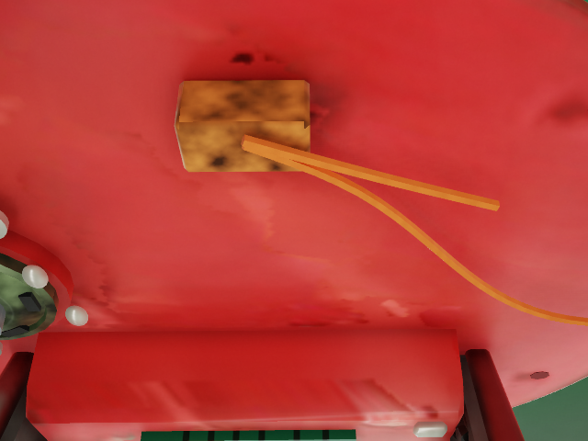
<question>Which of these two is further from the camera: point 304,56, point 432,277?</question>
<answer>point 432,277</answer>
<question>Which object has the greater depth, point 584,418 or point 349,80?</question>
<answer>point 584,418</answer>
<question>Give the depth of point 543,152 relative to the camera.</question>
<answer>3.0 in</answer>
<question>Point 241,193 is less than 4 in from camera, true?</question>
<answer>yes</answer>
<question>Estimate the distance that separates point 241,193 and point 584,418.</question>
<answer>14.9 in</answer>
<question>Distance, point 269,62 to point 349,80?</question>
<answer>0.3 in</answer>
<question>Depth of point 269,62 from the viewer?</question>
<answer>2.6 in</answer>
